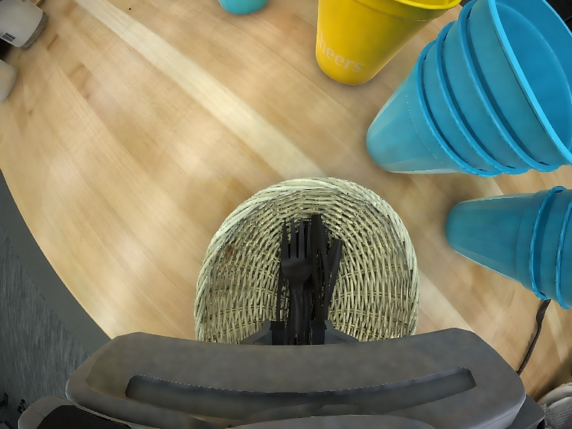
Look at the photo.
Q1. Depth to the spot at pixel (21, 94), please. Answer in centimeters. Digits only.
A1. 20.1

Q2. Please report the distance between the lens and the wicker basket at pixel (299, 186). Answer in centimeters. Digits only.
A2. 15.4

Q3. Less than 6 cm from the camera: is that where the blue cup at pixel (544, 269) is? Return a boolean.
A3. false

